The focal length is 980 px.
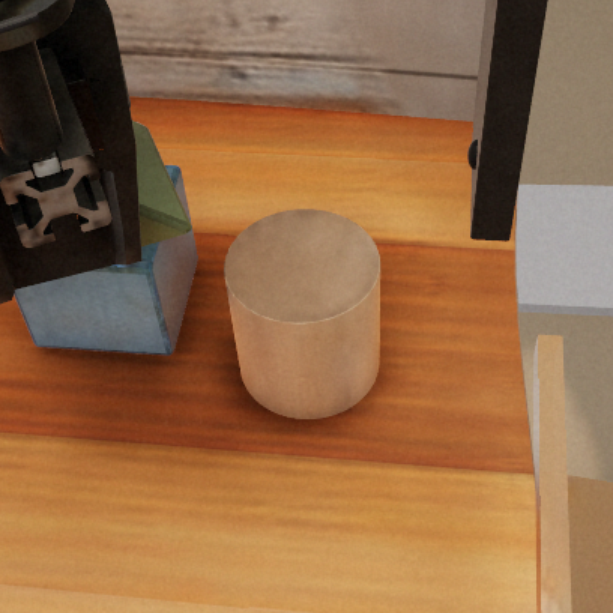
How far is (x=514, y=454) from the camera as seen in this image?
18.7 centimetres

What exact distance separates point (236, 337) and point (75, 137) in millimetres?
89

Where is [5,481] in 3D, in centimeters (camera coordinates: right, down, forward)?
(-5.8, 3.4, 18.9)

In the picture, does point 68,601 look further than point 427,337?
No

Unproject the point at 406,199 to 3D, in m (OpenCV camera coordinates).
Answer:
(0.024, -0.026, 0.235)

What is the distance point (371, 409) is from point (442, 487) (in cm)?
2.2

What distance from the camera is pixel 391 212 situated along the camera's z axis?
23.2 centimetres

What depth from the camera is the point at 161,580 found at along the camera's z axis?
17.4 centimetres

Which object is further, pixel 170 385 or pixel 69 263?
pixel 170 385

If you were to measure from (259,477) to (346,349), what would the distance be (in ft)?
0.100

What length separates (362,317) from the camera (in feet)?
0.583

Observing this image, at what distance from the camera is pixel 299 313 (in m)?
0.173

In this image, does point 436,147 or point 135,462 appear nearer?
point 135,462

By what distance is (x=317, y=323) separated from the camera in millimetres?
172

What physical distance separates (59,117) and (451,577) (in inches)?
4.25

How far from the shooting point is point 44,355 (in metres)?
0.209

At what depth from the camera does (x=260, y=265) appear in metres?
0.181
